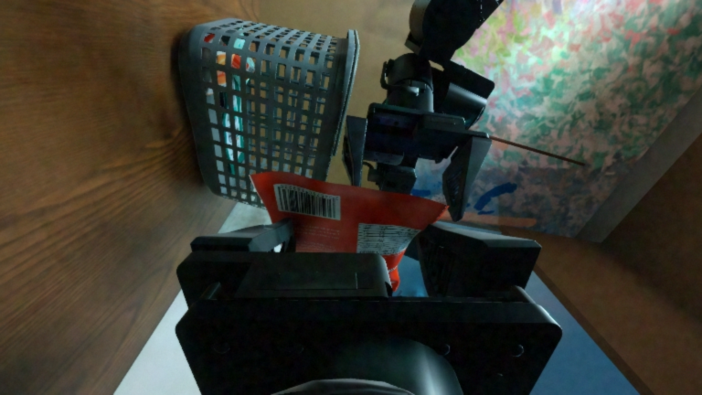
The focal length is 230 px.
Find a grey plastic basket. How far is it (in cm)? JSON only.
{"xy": [208, 143], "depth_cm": 44.1}
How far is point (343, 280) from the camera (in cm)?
7.0
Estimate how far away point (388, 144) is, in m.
0.255
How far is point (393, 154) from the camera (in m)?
0.265
